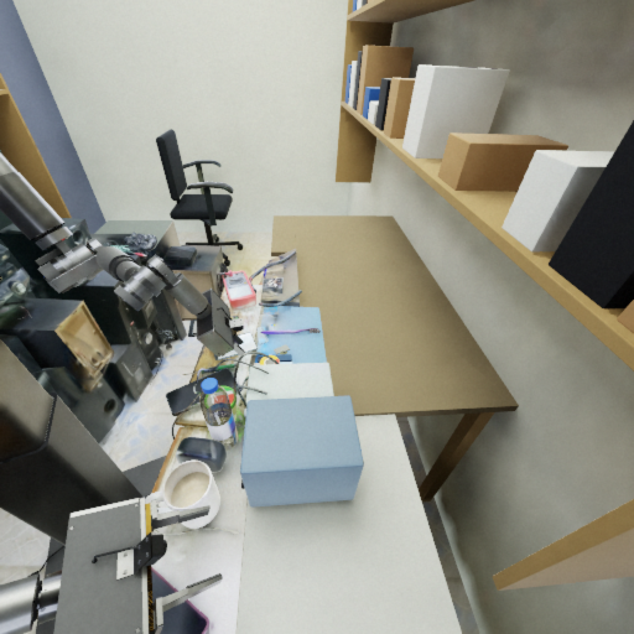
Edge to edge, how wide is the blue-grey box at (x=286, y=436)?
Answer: about 8.0in
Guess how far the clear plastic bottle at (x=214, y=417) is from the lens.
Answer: about 23.2in
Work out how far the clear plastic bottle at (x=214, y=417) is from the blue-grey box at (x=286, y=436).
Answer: about 5.8in
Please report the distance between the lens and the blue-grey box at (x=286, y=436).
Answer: about 21.5in
